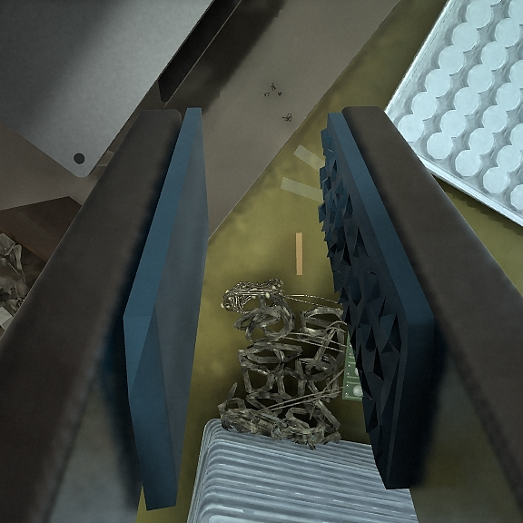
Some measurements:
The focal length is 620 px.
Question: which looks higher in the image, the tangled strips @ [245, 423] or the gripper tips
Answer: the gripper tips

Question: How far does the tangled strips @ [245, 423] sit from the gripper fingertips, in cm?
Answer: approx. 20.9 centimeters

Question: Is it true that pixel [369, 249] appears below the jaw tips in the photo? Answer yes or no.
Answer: yes

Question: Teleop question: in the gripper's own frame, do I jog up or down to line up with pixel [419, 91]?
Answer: down

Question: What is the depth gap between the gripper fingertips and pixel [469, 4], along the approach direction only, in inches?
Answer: approx. 8.1 inches

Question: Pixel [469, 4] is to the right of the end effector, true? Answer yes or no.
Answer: yes

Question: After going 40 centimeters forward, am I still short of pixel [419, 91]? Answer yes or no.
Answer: no

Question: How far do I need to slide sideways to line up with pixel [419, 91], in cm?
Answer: right: 7.6 centimeters

